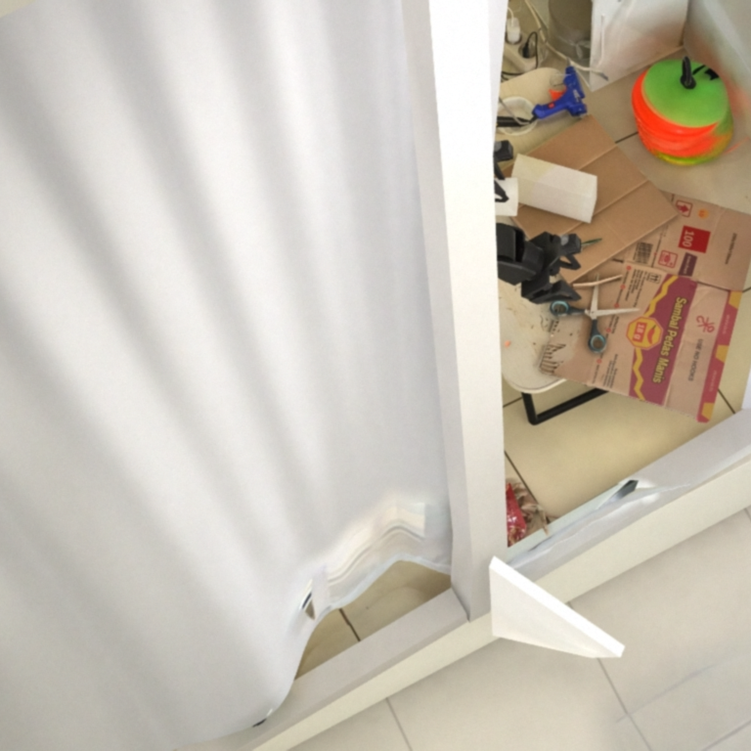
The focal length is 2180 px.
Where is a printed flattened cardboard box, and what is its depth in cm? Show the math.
Pixel: (669, 275)
Edge pixels: (578, 278), (735, 320)
Span in the image = √((735 - 578)² + (320 - 278)²) = 163 px
Actual span ≈ 28.3 cm
Depth = focal length × actual span / span in the image = 2180 × 28.3 / 163 = 378.5 cm
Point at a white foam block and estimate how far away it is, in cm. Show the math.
Pixel: (538, 183)
Edge pixels: (547, 210), (560, 165)
Span in the image = √((560 - 547)² + (210 - 165)²) = 47 px
Actual span ≈ 8.7 cm
Depth = focal length × actual span / span in the image = 2180 × 8.7 / 47 = 403.5 cm
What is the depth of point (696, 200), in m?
3.903
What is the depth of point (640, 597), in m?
4.080
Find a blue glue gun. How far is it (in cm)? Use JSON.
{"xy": [572, 92], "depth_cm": 399.5}
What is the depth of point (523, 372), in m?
3.778
